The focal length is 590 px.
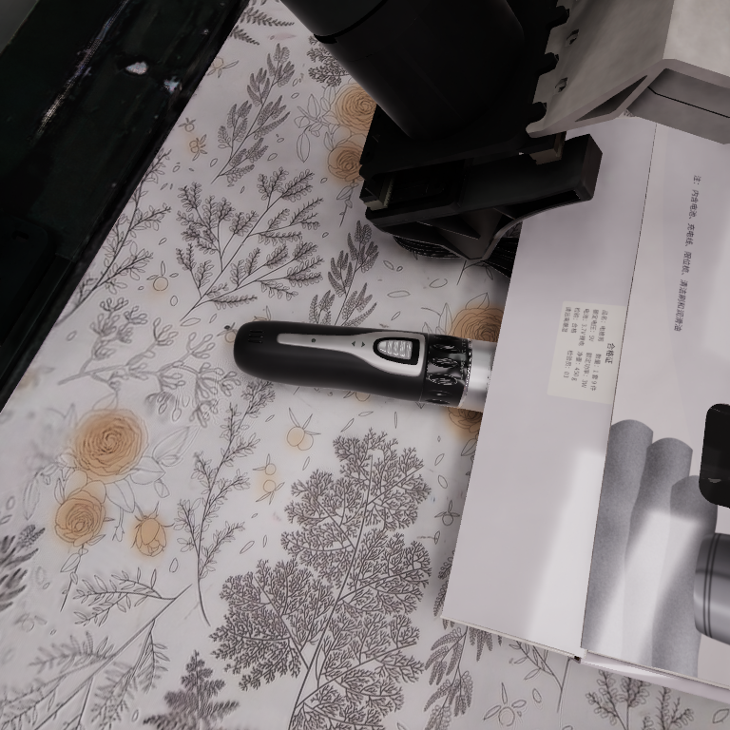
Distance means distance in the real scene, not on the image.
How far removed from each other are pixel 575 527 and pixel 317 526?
0.429ft

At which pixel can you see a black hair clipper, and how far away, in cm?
[285,359], 30.4 cm

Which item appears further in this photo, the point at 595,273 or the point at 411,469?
the point at 411,469

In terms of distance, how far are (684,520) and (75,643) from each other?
29.7cm

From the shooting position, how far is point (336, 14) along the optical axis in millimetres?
184

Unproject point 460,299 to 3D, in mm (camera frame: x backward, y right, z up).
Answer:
(-350, 56, 38)

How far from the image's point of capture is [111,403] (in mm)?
333

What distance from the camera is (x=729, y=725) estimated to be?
29.0cm

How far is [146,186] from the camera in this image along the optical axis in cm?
37.0

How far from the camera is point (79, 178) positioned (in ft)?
1.222

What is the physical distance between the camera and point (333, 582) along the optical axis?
1.011 ft

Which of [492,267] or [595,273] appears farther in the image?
[492,267]

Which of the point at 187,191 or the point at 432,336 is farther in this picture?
the point at 187,191

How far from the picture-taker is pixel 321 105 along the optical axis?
385mm

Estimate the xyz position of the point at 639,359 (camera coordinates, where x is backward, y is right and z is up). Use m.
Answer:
(-0.275, 0.127, 0.002)

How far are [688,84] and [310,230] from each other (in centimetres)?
23.0

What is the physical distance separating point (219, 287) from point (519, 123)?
20.7 centimetres

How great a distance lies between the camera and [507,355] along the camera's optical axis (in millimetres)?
294
